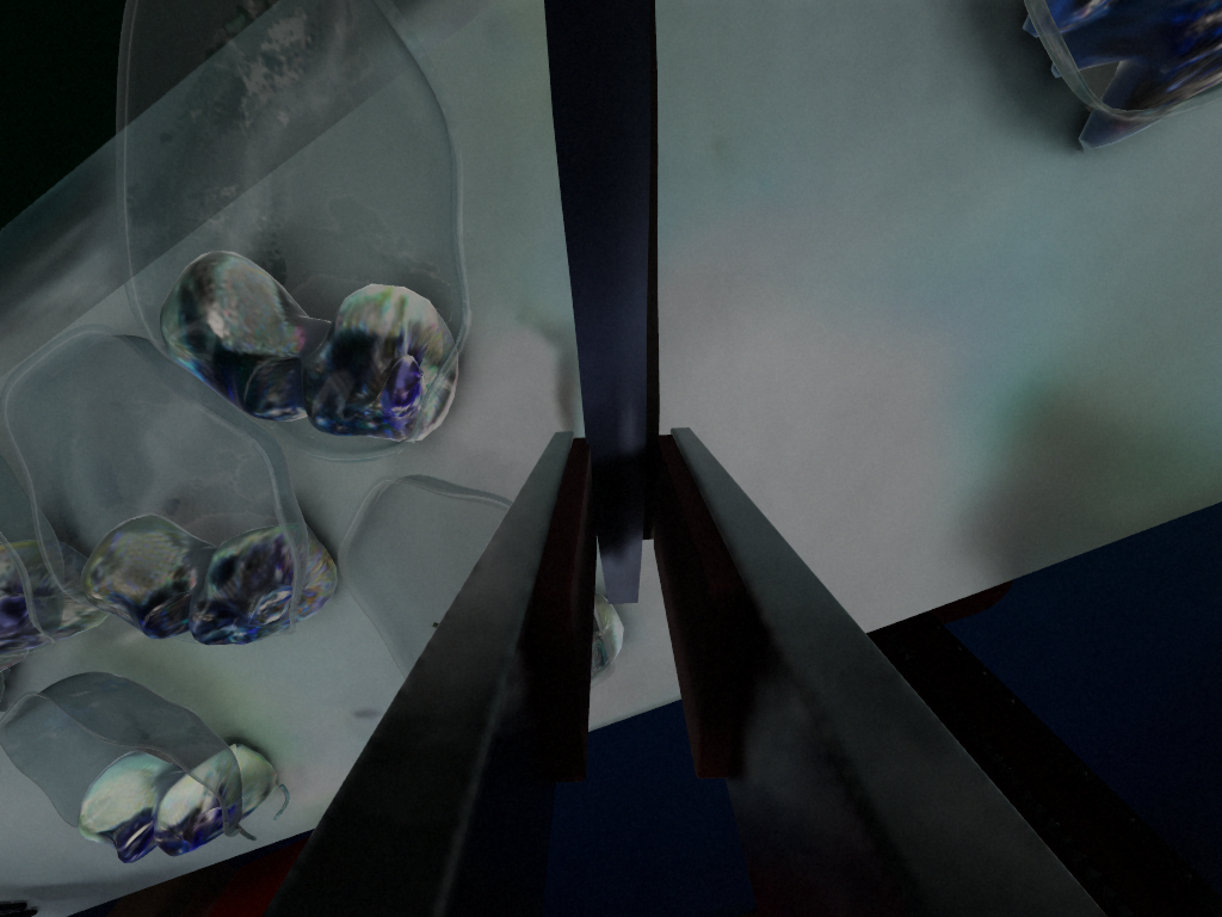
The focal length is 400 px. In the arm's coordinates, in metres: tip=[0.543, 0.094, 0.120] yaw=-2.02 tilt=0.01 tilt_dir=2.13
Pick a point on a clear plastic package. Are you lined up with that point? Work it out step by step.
Clear plastic package: at (255, 269)
Going straight down, the gripper lands at: (616, 380)
Error right in the image ≈ -0.128 m
Error up in the image ≈ 0.047 m
Image right, in the arm's axes = (cos(yaw), sin(yaw)) = (cos(-2.02), sin(-2.02)) = (-0.434, -0.901)
Image up, in the arm's axes = (-sin(yaw), cos(yaw)) = (0.901, -0.434)
Move = error right × image right + error up × image up = -0.128 × (-0.434, -0.901) + 0.047 × (0.901, -0.434) = (0.098, 0.095) m
Target = tip + move = (0.543, 0.094) + (0.098, 0.095) = (0.641, 0.189) m
Distance to move = √(0.098² + 0.095²) = 0.136 m
Lined up (within 0.02 m)? 0.136 ≥ 0.02, so no
